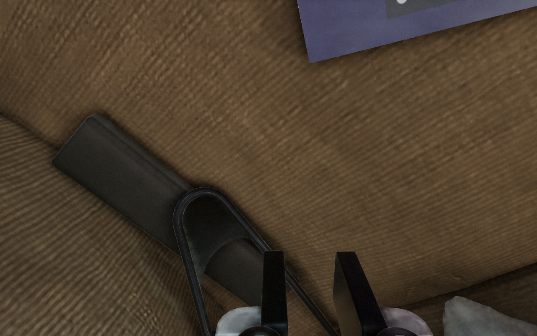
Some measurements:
gripper-frame up/down to the spot at pixel <518, 82> (millimetres; count down as positive) = -61
gripper-frame up/down to the spot at pixel <186, 155> (millimetres; positive means down) = -6
gripper-frame up/down to the spot at pixel <6, 19> (millimetres; count down as positive) = -94
wrist-cam end effector alignment to the dark remote at <133, 168> (millimetres; count right and down as positive) = [-106, 0]
left or right from the fingertips to the black bent wire at <192, 225> = left
the spot at pixel <6, 19> lateral side vs the fingertips = left
